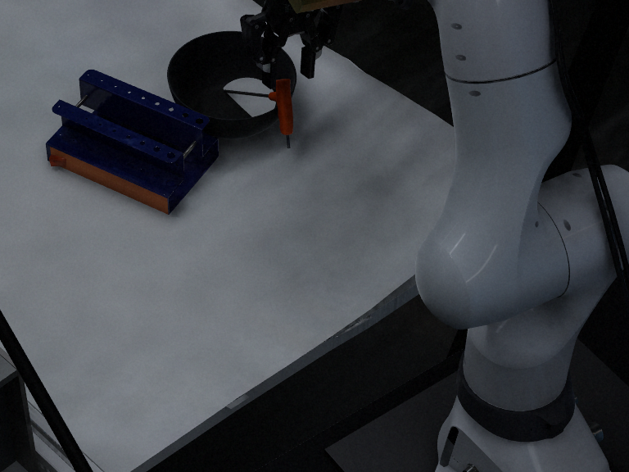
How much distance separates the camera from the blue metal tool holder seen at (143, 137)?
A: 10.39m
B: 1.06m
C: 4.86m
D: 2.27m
D
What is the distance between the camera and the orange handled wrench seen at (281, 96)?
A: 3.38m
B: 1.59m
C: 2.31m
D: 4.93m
C
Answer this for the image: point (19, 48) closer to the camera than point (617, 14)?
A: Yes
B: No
A
